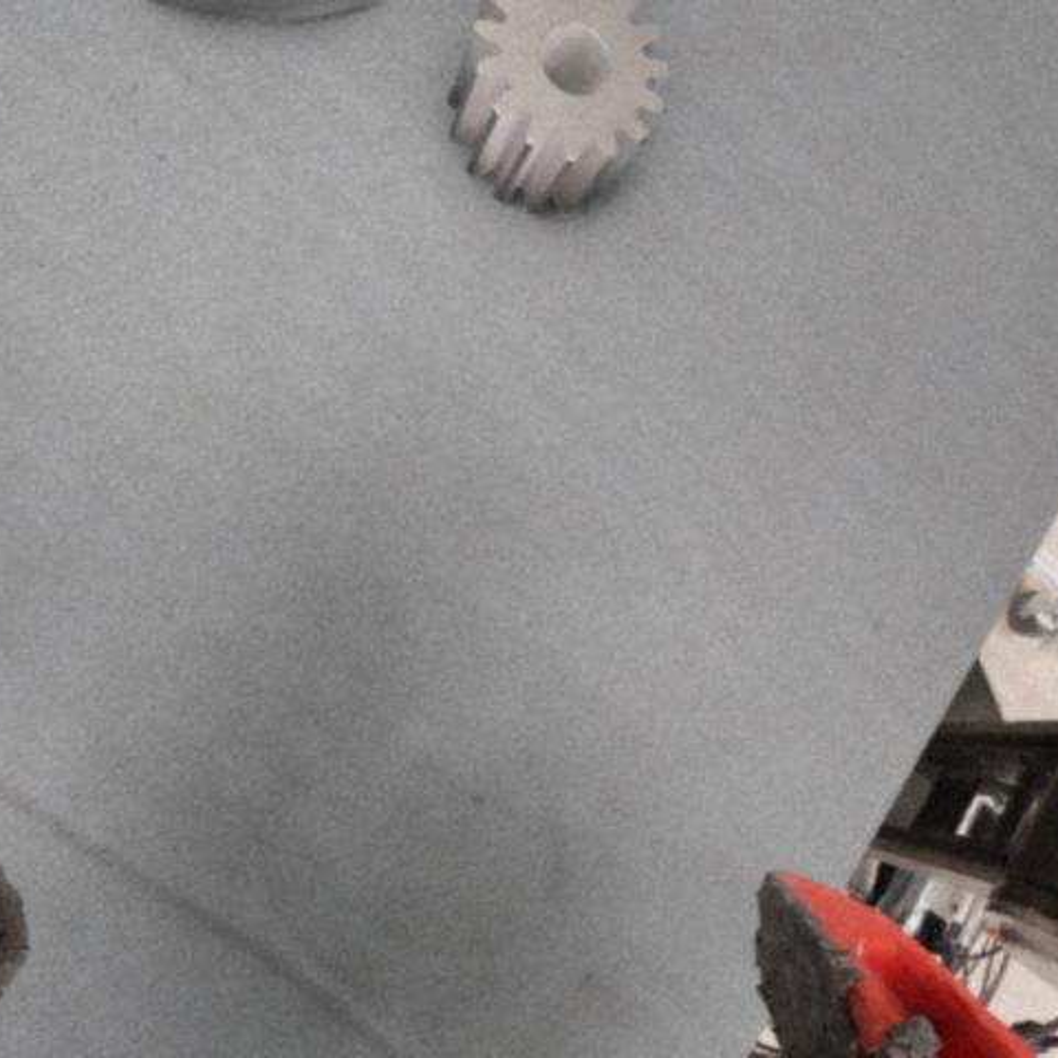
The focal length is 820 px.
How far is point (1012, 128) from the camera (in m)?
0.23
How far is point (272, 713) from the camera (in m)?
0.17
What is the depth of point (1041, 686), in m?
1.34
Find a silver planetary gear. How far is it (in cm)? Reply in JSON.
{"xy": [549, 100], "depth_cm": 16.4}
